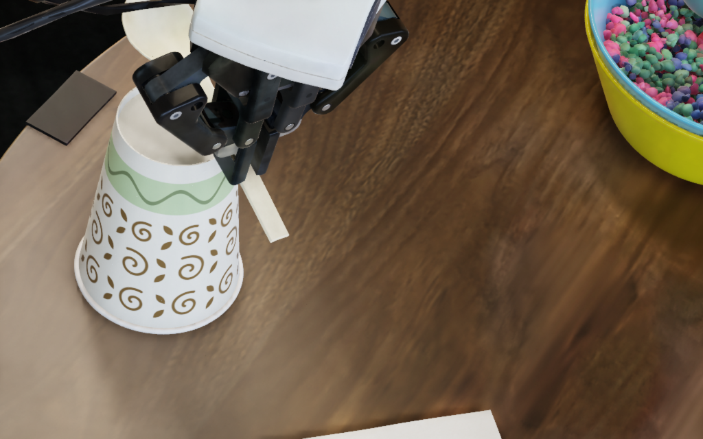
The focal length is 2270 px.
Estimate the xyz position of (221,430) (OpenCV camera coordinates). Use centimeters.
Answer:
(-6.4, 10.4, 112.5)

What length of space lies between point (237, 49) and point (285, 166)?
391mm

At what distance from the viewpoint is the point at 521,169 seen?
1.272 m

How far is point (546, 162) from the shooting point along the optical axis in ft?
4.192

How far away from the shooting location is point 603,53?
1236mm

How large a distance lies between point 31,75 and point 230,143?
5.674 ft

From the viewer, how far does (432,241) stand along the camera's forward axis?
1.227 metres

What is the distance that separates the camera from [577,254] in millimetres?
1236

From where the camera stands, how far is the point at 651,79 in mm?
1277

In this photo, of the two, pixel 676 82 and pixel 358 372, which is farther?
pixel 676 82

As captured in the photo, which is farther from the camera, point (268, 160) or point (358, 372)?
point (358, 372)

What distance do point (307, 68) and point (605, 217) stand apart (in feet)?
1.422

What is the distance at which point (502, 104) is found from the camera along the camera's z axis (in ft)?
4.275

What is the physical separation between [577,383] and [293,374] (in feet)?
0.487

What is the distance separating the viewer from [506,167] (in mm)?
1271

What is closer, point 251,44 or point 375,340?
point 251,44

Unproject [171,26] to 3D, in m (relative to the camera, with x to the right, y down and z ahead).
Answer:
(-0.087, -0.094, 1.102)
